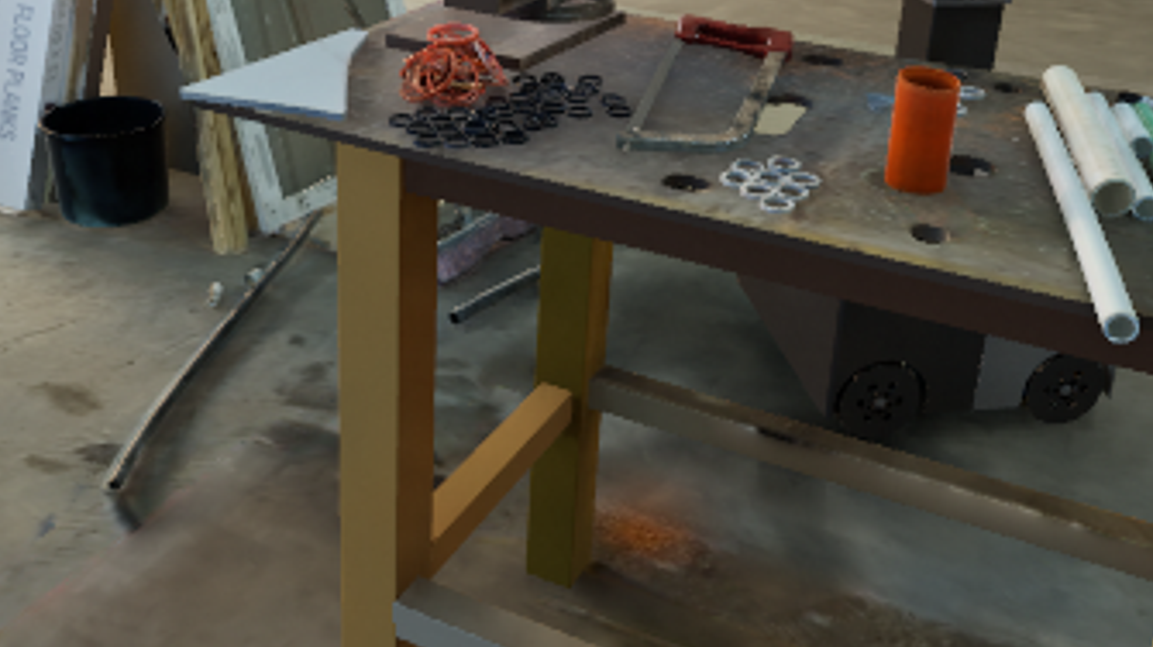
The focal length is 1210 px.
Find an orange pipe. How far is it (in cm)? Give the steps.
Pixel: (924, 94)
Endpoints: (913, 192), (931, 69)
Size in the image = sqrt((931 - 913)^2 + (192 - 69)^2) = 124 px
Real size: about 10.1 cm
Distance from the camera = focal length * real size / size in the image = 1210 * 10.1 / 124 = 98.6 cm
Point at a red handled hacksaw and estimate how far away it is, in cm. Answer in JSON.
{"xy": [734, 39], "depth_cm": 134.7}
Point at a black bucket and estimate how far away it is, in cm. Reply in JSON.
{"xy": [98, 166], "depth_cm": 261.7}
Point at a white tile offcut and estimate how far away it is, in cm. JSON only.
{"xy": [297, 87], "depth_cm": 114.9}
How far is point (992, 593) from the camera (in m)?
1.682
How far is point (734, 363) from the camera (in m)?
2.220
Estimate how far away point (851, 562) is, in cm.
173.5
